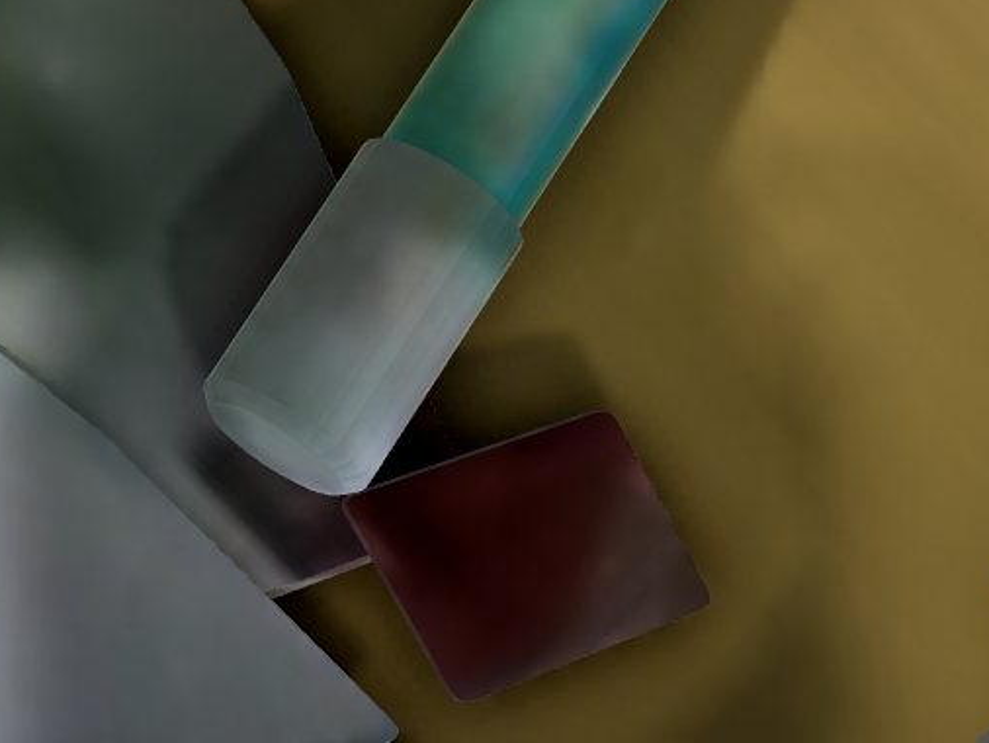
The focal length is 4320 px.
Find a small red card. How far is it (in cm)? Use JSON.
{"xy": [561, 560], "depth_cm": 52.7}
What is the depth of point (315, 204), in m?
0.534
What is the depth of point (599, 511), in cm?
52.8
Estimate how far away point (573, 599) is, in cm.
52.7
